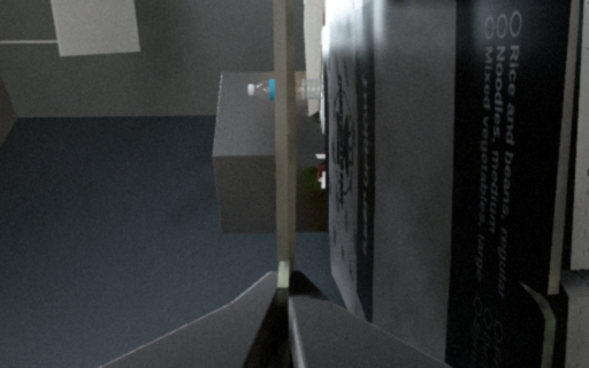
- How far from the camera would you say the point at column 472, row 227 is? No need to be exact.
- The estimated depth of the point at column 472, row 227 from the camera is 13 centimeters.
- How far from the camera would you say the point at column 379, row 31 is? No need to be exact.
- The estimated depth of the point at column 379, row 31 from the camera is 22 centimeters.
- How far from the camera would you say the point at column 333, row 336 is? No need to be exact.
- The estimated depth of the point at column 333, row 336 from the camera is 7 centimeters.
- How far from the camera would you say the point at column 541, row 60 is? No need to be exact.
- The estimated depth of the point at column 541, row 60 from the camera is 9 centimeters.
